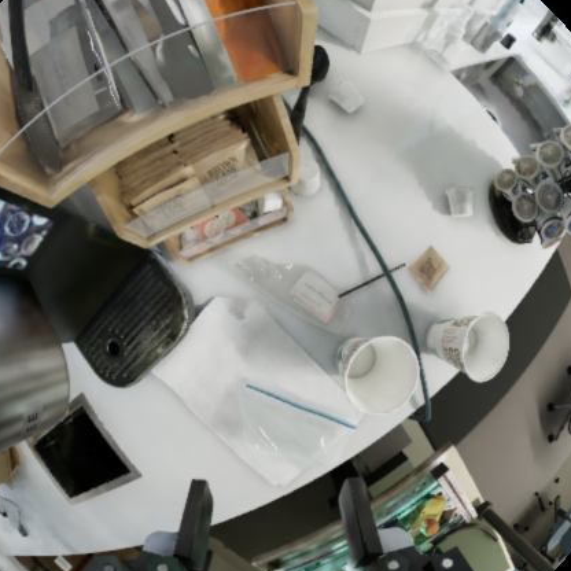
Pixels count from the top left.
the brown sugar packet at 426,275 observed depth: 38.5 centimetres
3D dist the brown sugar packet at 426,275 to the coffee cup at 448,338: 11.0 centimetres
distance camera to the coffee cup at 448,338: 31.4 centimetres
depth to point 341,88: 36.5 centimetres
